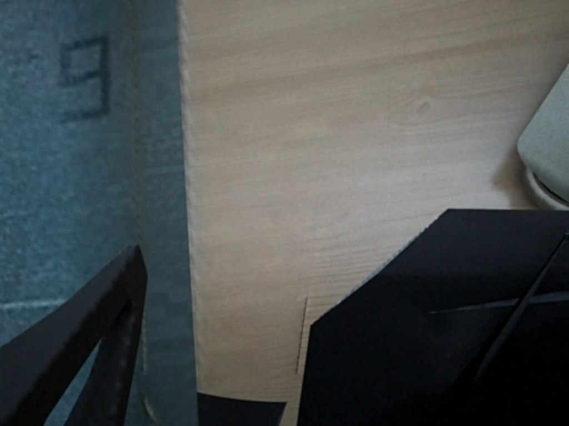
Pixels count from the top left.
viewer distance to the spot at <216, 186> (cm): 34.3
more remote of the spot at <364, 28> and the spot at <410, 336>: spot at <364, 28>
distance from the spot at <364, 28> to the spot at <130, 256> (cm): 27.4
the spot at <364, 163> depth (from camera) (cm): 32.6
the spot at <130, 256> distance from lens (cm): 13.0
